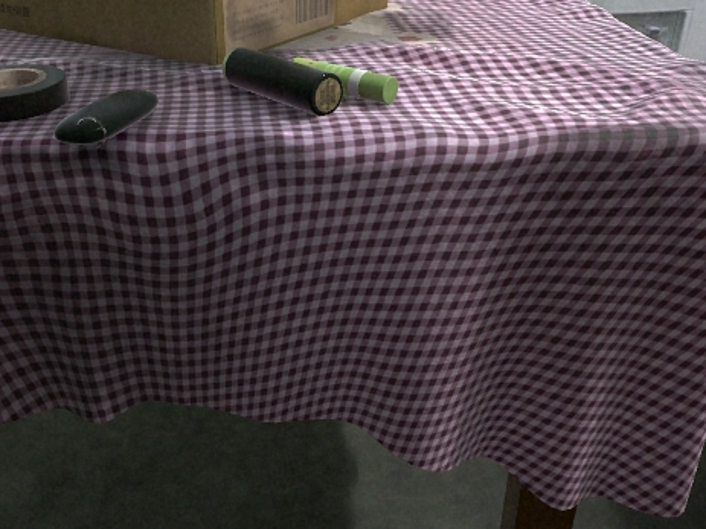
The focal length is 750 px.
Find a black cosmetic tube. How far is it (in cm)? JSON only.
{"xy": [229, 67], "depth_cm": 39.7}
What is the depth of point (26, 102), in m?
0.374
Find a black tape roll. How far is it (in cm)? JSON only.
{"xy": [38, 92], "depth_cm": 37.7}
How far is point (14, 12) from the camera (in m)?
0.556
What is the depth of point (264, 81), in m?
0.375
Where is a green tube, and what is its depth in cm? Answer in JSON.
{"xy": [385, 86], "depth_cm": 36.4}
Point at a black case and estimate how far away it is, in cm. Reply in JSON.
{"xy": [101, 112], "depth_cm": 33.9}
